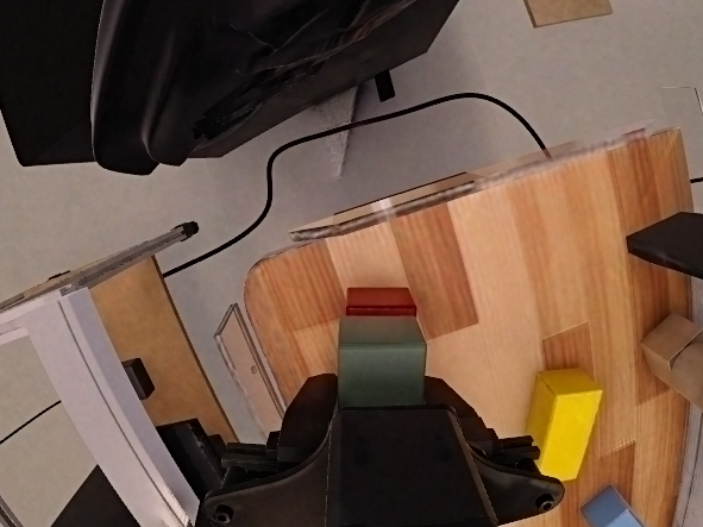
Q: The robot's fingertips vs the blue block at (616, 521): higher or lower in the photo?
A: higher
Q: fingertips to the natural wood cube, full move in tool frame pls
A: 17.3 centimeters right, then 0.7 centimeters up, then 2.9 centimeters forward
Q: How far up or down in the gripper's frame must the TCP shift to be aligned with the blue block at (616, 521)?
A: 12.4 centimeters down
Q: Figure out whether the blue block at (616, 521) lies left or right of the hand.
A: right
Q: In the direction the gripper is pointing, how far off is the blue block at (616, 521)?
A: 2.0 centimeters
